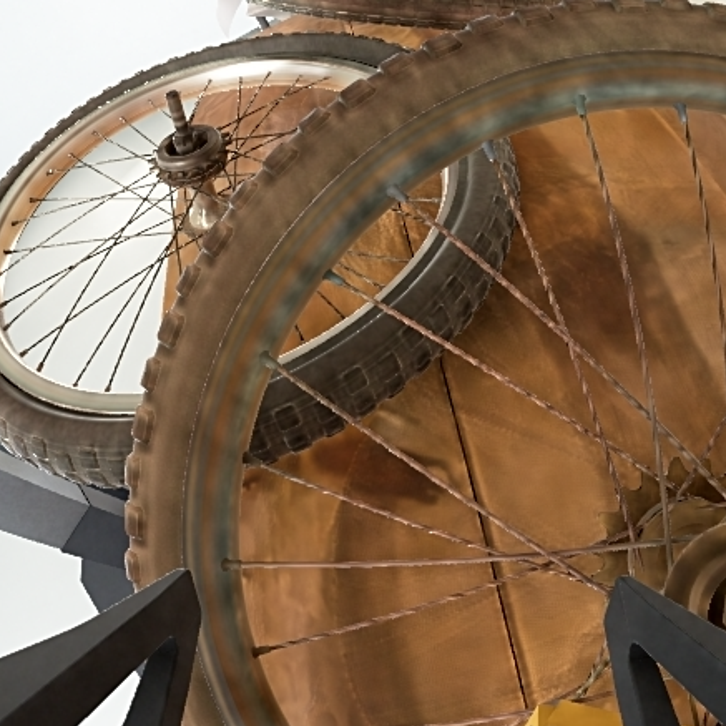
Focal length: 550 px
**Question:** Ignoring left-right and up-down, how far ahead of the fingers along the approach axis is the knobby tire located at (93, 439)?
A) 16.3 cm
B) 4.8 cm
C) 8.8 cm
**Answer:** A

**Question:** What's the depth of the blue rim wheel located at (311, 188) in this frame?
A) 14.2 cm
B) 20.7 cm
C) 30.3 cm
**Answer:** B

**Question:** How deep is the silver wheel located at (190, 166) relative to the fingertips, in the gripper's pointing direction?
A) 14.5 cm
B) 145.7 cm
C) 67.6 cm
D) 31.3 cm
**Answer:** D

**Question:** Sighting down the gripper, is the blue rim wheel located at (311, 188) within 4 cm of that line?
A) Yes
B) No
**Answer:** B

**Question:** What is the up/down distance the TCP must travel in the tool frame to align with the silver wheel located at (190, 166)?
A) up by 9.7 cm
B) down by 9.7 cm
**Answer:** A

